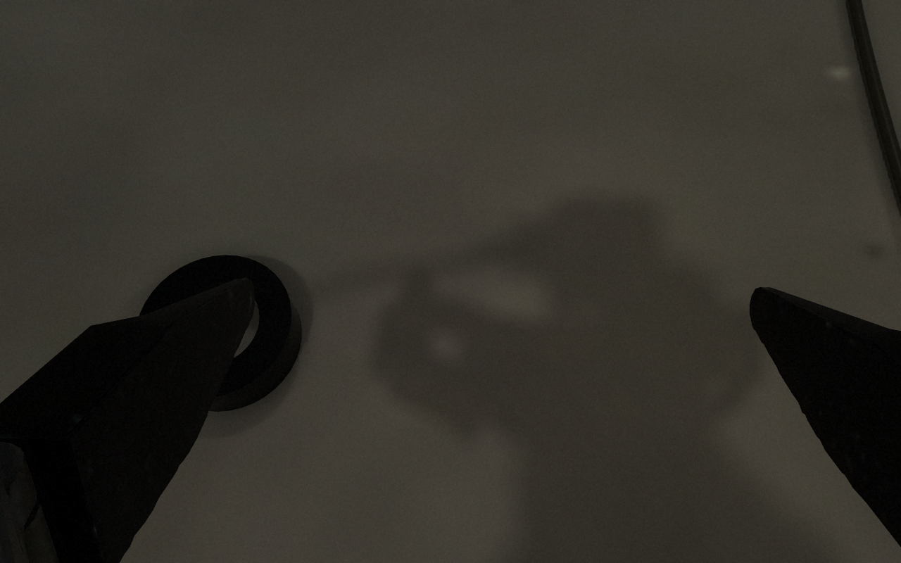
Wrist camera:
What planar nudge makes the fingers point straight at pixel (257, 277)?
Left: 88 millimetres, down: 45 millimetres
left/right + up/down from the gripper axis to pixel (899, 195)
Right: 183 millimetres, down: 24 millimetres
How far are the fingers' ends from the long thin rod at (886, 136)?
253 millimetres
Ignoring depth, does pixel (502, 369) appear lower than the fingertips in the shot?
Yes
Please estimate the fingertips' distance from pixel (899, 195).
237 millimetres
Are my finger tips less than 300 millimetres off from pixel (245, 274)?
Yes
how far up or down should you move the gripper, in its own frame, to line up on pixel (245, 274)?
Down: 44 millimetres
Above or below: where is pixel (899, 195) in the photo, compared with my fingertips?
Above
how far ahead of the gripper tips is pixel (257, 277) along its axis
100 millimetres
